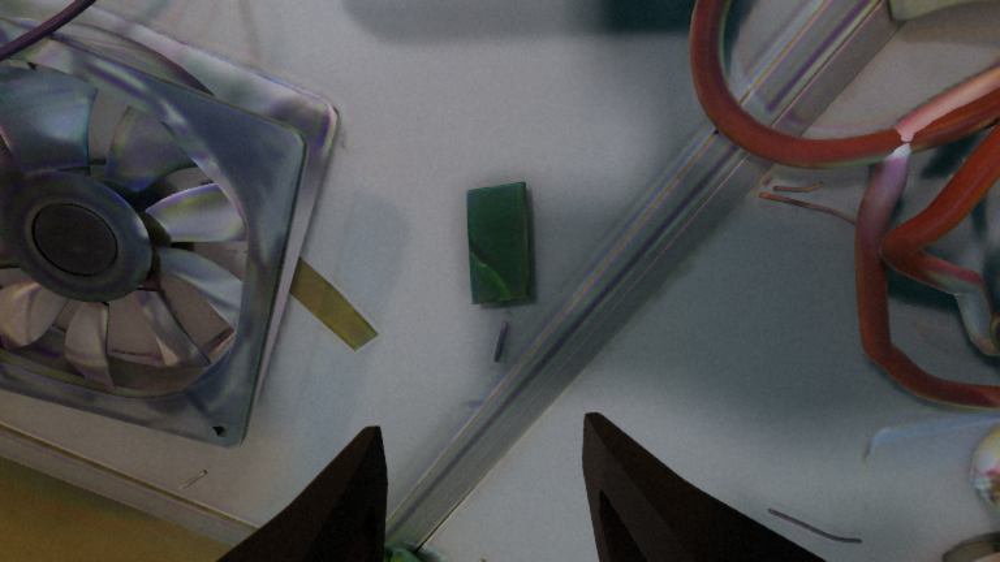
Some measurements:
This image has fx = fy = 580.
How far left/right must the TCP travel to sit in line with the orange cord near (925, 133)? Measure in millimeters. Something like 145 millimeters right.
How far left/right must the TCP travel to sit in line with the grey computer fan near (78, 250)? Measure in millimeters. Something like 121 millimeters left.
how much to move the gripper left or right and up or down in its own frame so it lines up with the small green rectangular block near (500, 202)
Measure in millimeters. You'd move 10 millimeters right and 16 millimeters up.
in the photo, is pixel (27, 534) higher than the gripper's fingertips No.
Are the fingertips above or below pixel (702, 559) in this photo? In the photo, the fingertips are above pixel (702, 559).
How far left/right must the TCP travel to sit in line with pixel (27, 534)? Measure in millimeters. Something like 179 millimeters left.
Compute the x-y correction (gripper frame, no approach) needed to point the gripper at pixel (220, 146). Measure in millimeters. It's 69 millimeters left and 43 millimeters up.
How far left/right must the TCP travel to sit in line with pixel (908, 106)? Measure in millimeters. Something like 146 millimeters right.
